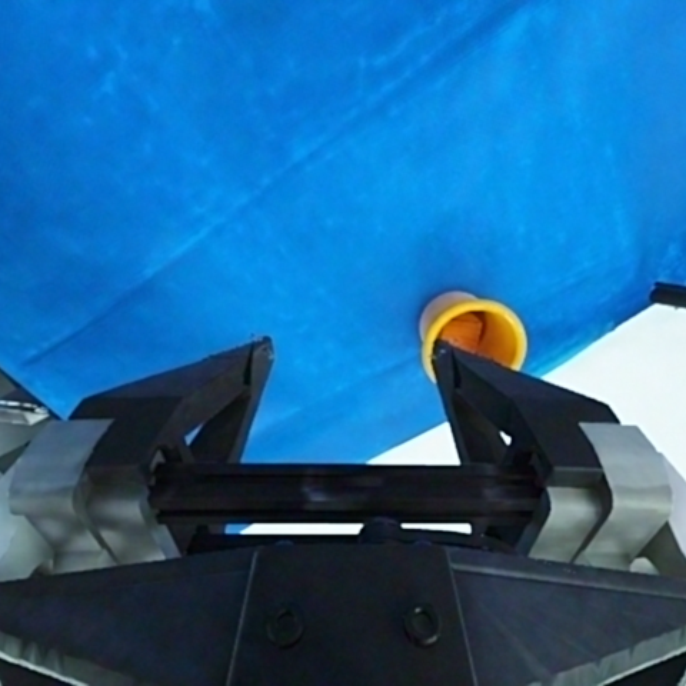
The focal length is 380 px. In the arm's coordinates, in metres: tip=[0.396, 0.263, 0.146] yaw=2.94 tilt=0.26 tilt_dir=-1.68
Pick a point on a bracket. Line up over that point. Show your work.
Bracket: at (22, 403)
Going straight down, the gripper lands at: (356, 297)
Gap right in the image ≈ -0.229 m
Gap up in the image ≈ -0.071 m
Image right, in the arm's axes = (cos(yaw), sin(yaw)) = (cos(2.94), sin(2.94)) = (-0.980, 0.200)
Image up, in the arm's axes = (-sin(yaw), cos(yaw)) = (-0.200, -0.980)
Move = gap right * image right + gap up * image up = -0.229 * (-0.980, 0.200) + (-0.071) * (-0.200, -0.980) = (0.239, 0.024) m
Goal = tip + move = (0.396, 0.263) + (0.239, 0.024) = (0.635, 0.287) m
Length of the move = sqrt(0.239^2 + 0.024^2) = 0.240 m
Lined up to begin with (within 0.02 m)? 0.240 >= 0.02, so no
